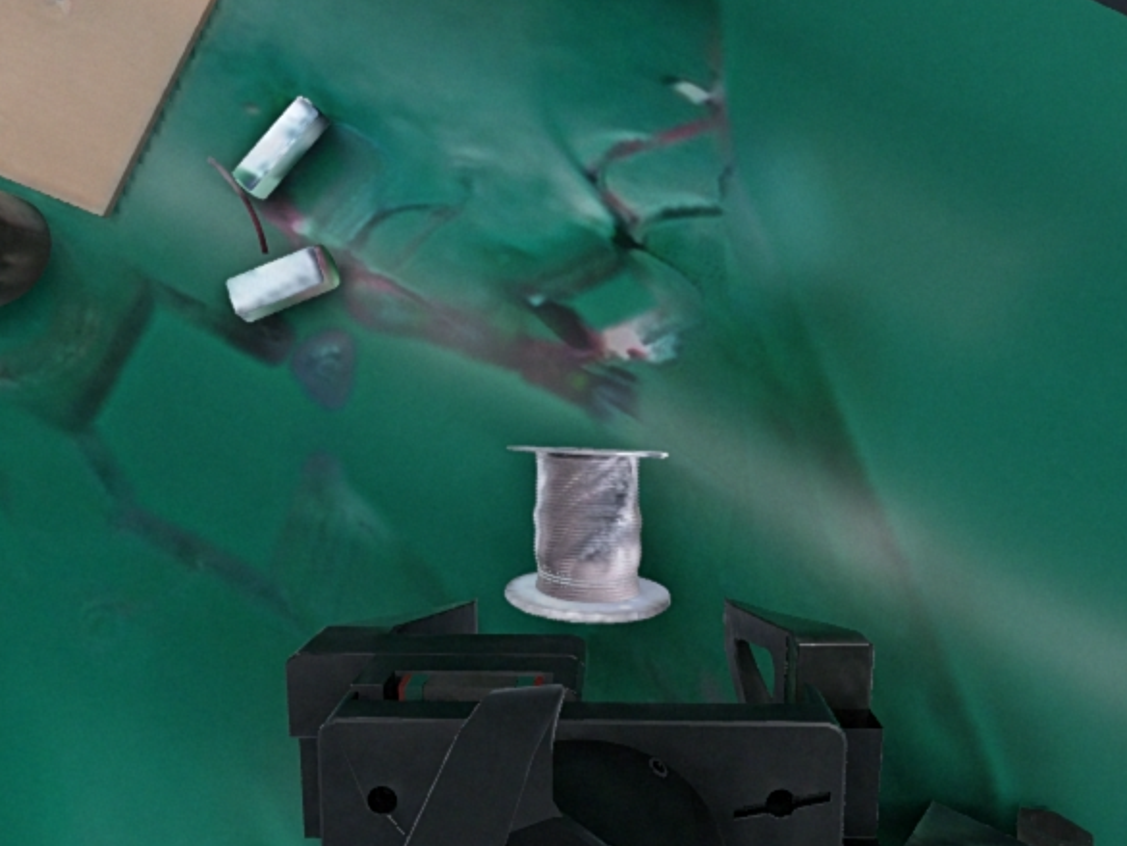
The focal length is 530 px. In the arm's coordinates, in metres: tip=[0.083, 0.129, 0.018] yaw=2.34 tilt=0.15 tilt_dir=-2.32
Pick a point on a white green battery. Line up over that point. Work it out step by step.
White green battery: pixel (295, 124)
Spot straight below the gripper: (602, 583)
Gap right in the picture: about -0.141 m
Gap up in the picture: about 0.211 m
Picture right, in the arm's axes = (cos(yaw), sin(yaw)) = (cos(2.34), sin(2.34)) = (-0.696, 0.718)
Picture up, in the arm's axes = (-sin(yaw), cos(yaw)) = (-0.718, -0.696)
Move = gap right * picture right + gap up * picture up = -0.141 * (-0.696, 0.718) + 0.211 * (-0.718, -0.696) = (-0.053, -0.248) m
Goal = tip + move = (0.083, 0.129) + (-0.053, -0.248) = (0.030, -0.119) m
Length of the move = sqrt((-0.053)^2 + (-0.248)^2) = 0.254 m
Lined up before moving (within 0.02 m)? 0.254 >= 0.02, so no
